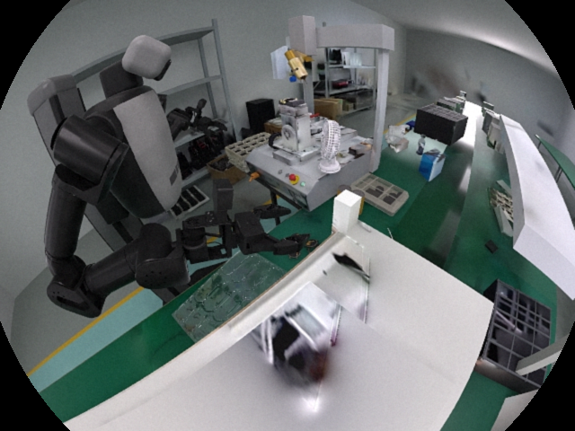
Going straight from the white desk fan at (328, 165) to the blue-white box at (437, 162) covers 63.7 cm.
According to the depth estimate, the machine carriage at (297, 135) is 82.6 cm from the camera.
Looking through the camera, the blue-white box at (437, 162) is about 89.2 cm away.
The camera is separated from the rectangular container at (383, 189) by 82.6 cm.
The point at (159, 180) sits 43.8 cm from the camera.
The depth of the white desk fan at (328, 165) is 80.7 cm.
